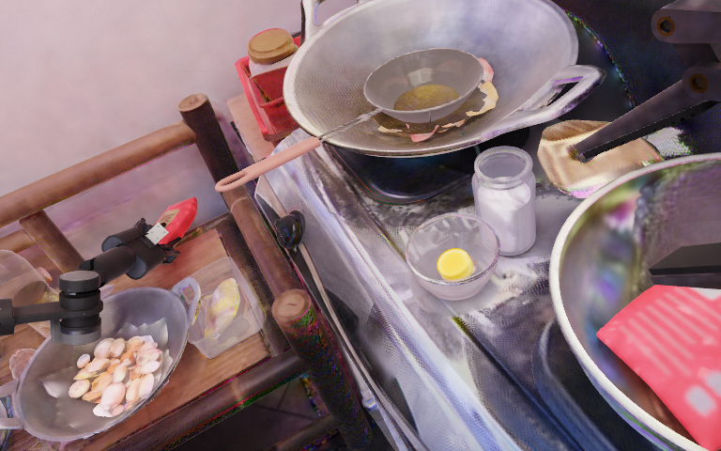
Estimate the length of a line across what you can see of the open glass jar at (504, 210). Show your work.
Actual size ≈ 10.5 cm
Edge pixels: (504, 146), (504, 255)
Size in pixels = 255 - 146 = 109 px
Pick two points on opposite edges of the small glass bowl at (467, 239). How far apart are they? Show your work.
Actual size ≈ 8.7 cm
Edge pixels: (426, 289), (480, 217)
Size in pixels = √((480 - 426)² + (289 - 217)²) = 90 px
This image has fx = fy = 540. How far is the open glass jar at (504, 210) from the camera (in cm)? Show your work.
Depth = focal length · actual size / size in pixels = 540 · 10.5 / 109 = 52.0 cm
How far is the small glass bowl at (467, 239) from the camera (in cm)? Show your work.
Depth = focal length · actual size / size in pixels = 540 · 8.7 / 90 = 52.2 cm
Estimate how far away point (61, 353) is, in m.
1.014
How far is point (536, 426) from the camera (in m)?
0.410
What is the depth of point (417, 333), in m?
0.503
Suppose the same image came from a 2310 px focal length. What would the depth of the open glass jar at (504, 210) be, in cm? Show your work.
Depth = focal length · actual size / size in pixels = 2310 · 10.5 / 109 = 222.5 cm
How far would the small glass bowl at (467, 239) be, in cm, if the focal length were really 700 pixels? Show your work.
Depth = focal length · actual size / size in pixels = 700 · 8.7 / 90 = 67.7 cm
